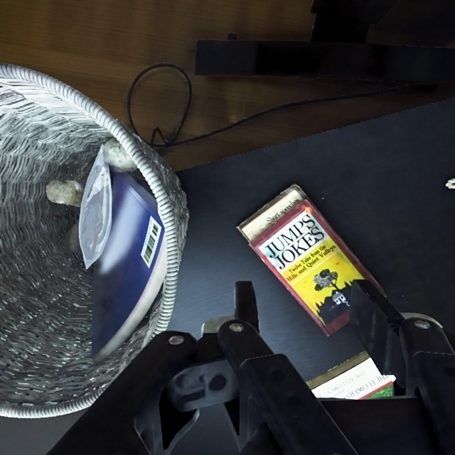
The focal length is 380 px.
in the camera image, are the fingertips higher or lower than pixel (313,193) lower
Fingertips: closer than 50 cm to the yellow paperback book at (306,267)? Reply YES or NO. YES
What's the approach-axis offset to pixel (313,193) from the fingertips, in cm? 39
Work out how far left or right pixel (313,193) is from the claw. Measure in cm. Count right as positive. +9
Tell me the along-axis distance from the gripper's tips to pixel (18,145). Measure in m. 0.28
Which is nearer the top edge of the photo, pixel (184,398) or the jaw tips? the jaw tips
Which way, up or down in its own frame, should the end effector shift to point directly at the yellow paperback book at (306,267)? down
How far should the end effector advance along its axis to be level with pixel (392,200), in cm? 38
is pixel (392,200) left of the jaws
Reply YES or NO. NO
